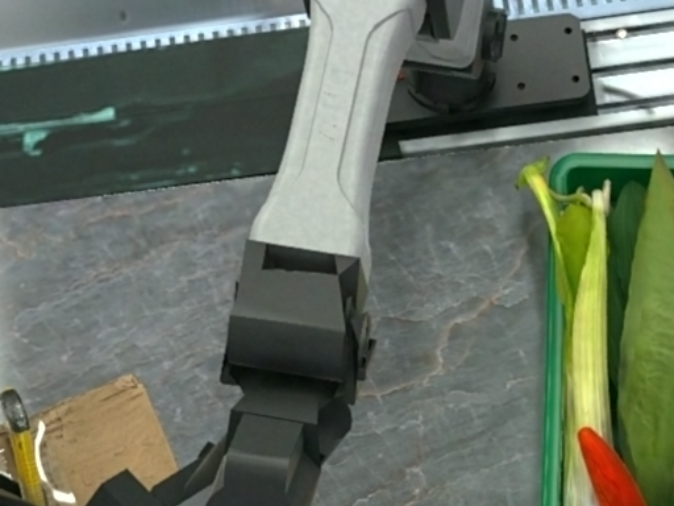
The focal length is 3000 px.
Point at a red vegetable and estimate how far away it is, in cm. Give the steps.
Position in the image: (606, 480)
Endpoints: (598, 505), (639, 490)
Apparent span = sqrt((639 - 598)^2 + (505 - 490)^2) = 44 px
True span: about 2.9 cm
Depth = focal length * true span / apparent span = 3000 * 2.9 / 44 = 197.7 cm
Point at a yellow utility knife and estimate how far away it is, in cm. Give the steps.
Position in the image: (25, 455)
Endpoints: (8, 387), (37, 505)
Apparent span = sqrt((37 - 8)^2 + (505 - 387)^2) = 122 px
True span: about 7.5 cm
Depth = focal length * true span / apparent span = 3000 * 7.5 / 122 = 184.4 cm
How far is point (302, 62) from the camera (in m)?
2.225
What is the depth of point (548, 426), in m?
2.040
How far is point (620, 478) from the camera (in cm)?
199.4
